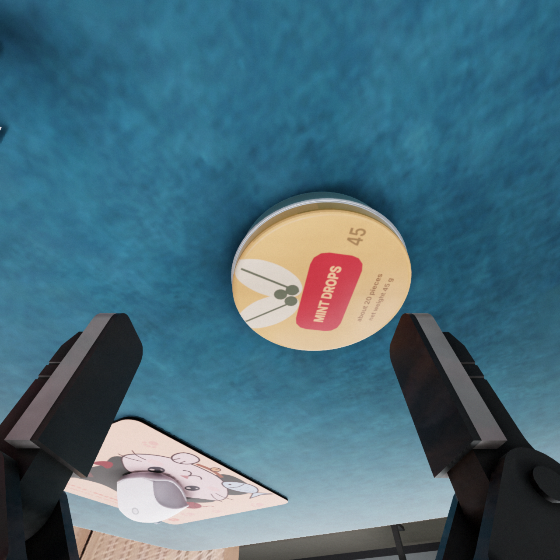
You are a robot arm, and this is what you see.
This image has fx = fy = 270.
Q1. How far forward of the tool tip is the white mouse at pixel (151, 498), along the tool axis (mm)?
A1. 13 millimeters

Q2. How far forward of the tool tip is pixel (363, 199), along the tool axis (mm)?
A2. 48 millimeters

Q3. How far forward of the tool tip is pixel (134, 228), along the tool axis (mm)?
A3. 47 millimeters

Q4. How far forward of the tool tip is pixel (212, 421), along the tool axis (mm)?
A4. 41 millimeters

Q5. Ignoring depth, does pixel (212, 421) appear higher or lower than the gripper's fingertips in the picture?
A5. lower

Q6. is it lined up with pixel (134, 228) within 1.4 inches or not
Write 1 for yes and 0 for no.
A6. 0

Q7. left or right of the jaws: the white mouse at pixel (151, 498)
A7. left

